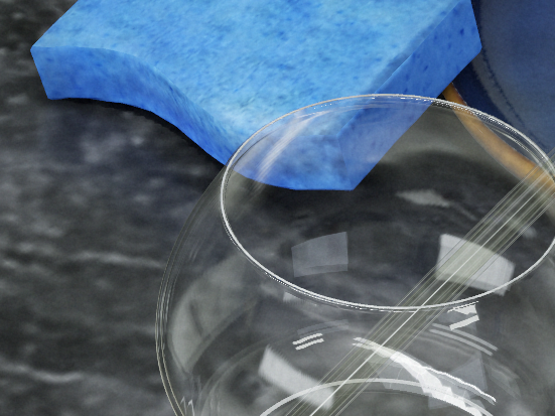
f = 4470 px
Pixel column 95, row 82 is at a depth of 1.3 m.
In camera coordinates, pixel column 119, row 383 has a depth of 1.3 m.
The blue sponge near column 234, row 17 appears at a camera distance of 1.3 m.
Along the camera's viewing axis, pixel column 200, row 165 is 1.3 m out.
Looking through the camera, pixel column 373, row 92 is about 1.3 m away.
In this image, the depth of pixel column 150, row 37 is roughly 1.3 m.
Relative to the camera, pixel column 404, row 74 sits at a depth of 1.3 m.
